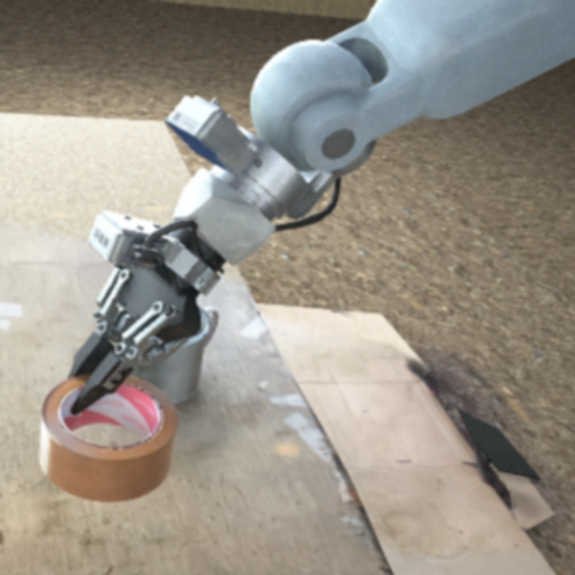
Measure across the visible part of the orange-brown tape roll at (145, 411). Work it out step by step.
Actual size ≈ 10.0 cm
Edge pixels: (39, 432), (174, 443)
Size in the image = √((174 - 39)² + (443 - 432)²) = 135 px
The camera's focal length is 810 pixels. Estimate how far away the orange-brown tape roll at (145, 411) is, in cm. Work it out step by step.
Depth = focal length · actual size / size in the image = 810 · 10.0 / 135 = 60.0 cm
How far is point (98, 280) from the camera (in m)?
1.01
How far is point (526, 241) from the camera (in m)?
2.03
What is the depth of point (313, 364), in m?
1.39
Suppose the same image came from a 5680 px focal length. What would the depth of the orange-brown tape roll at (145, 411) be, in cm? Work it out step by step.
Depth = focal length · actual size / size in the image = 5680 · 10.0 / 135 = 420.7 cm
